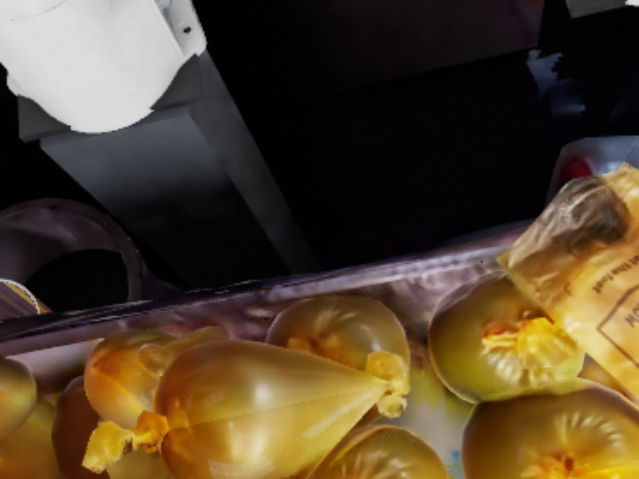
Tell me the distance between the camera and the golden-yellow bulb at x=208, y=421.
503 millimeters
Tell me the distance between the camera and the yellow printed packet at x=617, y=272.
533 millimeters
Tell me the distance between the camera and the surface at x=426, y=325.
696 millimeters
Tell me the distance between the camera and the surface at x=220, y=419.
501 millimeters
